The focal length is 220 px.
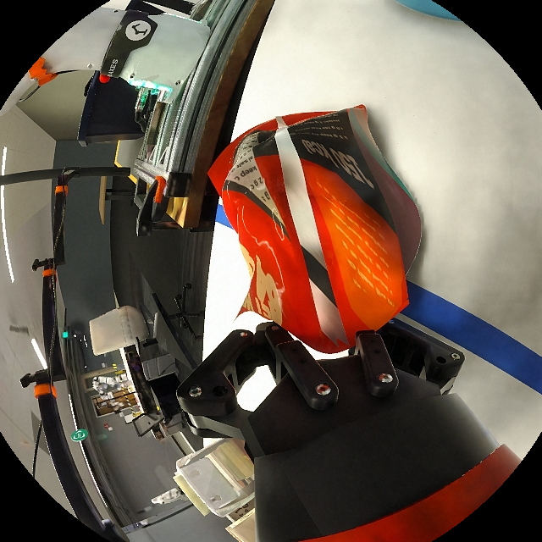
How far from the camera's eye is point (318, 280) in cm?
10.8

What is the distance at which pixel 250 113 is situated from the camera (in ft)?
0.681

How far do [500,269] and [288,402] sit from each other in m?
0.147

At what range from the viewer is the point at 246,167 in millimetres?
110

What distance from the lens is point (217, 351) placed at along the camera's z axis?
0.324 ft

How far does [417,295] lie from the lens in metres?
0.126

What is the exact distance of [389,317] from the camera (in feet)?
0.361

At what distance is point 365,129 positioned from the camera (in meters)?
0.117

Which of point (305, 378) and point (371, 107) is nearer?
point (305, 378)

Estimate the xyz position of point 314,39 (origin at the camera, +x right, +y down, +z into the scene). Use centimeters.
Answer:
(4.6, -24.4, 13.1)

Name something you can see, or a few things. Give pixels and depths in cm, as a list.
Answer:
- red snack bag (345, 257): 10.9 cm

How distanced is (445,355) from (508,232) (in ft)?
0.296

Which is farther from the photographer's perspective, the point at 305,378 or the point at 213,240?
the point at 213,240

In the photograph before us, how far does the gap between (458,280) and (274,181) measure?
131mm

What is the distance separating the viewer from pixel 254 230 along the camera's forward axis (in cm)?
11.4

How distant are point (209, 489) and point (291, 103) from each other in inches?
19.65

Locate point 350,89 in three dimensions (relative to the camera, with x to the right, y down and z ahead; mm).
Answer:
(66, -152, 128)

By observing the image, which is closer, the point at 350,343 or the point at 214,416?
the point at 214,416
